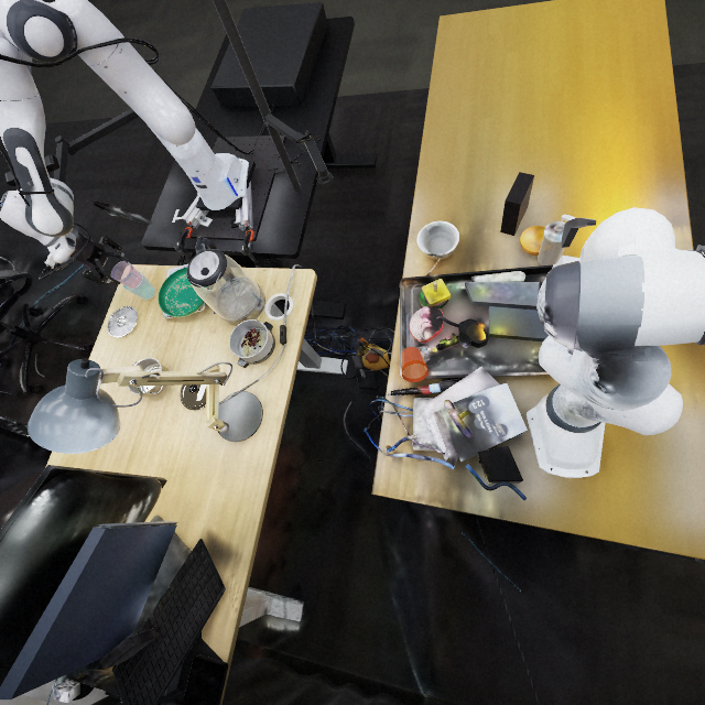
The orange-red cup @ (410,368) — depth? Answer: 1.22 m
Checking: how far is the black keyboard @ (155,672) from my camera right now? Answer: 0.96 m
I'd like the distance from the camera to the pink cup @ (122,268). Answer: 1.38 m
What is the distance between the camera and the black box @ (521,188)? Answer: 1.20 m
In this picture, how far from the camera is the clear glass kettle @ (242,302)? Answer: 1.24 m
Checking: how far is point (75,652) from my camera right now? Answer: 0.86 m
